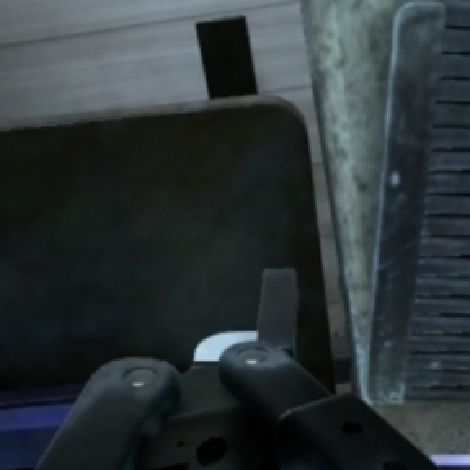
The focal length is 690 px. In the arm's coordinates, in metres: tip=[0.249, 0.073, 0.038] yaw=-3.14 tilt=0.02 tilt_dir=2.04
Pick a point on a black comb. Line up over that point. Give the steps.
Black comb: pixel (418, 62)
Going straight down, the gripper lands at: (397, 197)
Gap right in the picture ≈ 0.004 m
Gap up in the picture ≈ 0.046 m
Picture right, in the arm's axes = (cos(yaw), sin(yaw)) = (cos(-3.14), sin(-3.14)) = (-1.000, -0.002)
Picture up, in the arm's axes = (-sin(yaw), cos(yaw)) = (0.002, -1.000)
Move = gap right * picture right + gap up * picture up = 0.004 * (-1.000, -0.002) + 0.046 * (0.002, -1.000) = (-0.004, -0.046) m
New position = tip + move = (0.249, 0.073) + (-0.004, -0.046) = (0.245, 0.027) m
Distance to move = sqrt((-0.004)^2 + (-0.046)^2) = 0.046 m
Already lined up (within 0.02 m)? 0.046 >= 0.02, so no
